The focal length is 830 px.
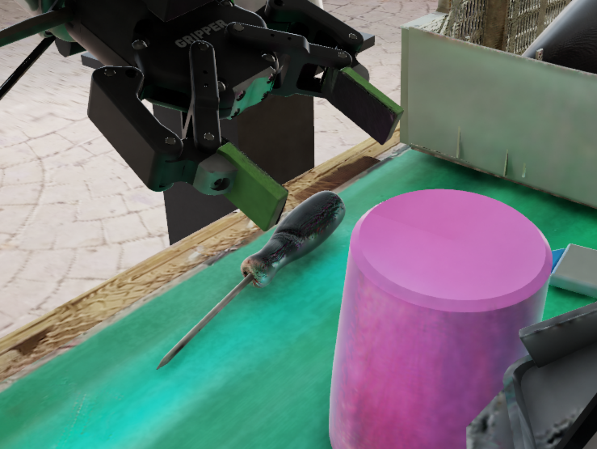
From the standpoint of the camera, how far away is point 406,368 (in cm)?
37.2

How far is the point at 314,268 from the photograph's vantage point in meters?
0.61

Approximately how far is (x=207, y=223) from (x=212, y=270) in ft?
1.33

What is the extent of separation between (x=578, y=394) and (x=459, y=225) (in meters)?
0.16

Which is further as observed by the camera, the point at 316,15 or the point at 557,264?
the point at 557,264

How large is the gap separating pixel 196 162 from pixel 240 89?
0.181ft

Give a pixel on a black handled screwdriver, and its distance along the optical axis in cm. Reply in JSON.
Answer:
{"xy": [296, 241], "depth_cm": 58.6}

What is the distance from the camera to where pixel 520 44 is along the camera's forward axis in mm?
857

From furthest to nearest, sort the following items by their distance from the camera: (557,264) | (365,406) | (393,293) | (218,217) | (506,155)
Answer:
(218,217), (506,155), (557,264), (365,406), (393,293)

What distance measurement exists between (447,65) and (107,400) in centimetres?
38.6

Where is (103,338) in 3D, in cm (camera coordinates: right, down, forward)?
(-12.7, 7.4, 54.0)

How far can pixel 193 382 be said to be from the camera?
1.665 ft

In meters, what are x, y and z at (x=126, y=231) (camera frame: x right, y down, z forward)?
(-0.444, 0.019, 2.136)

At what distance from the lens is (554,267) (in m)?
0.58

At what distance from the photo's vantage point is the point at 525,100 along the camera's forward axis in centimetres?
64.6

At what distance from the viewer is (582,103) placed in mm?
614

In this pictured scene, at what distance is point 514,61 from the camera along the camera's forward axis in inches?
25.15

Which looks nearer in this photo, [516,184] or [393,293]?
[393,293]
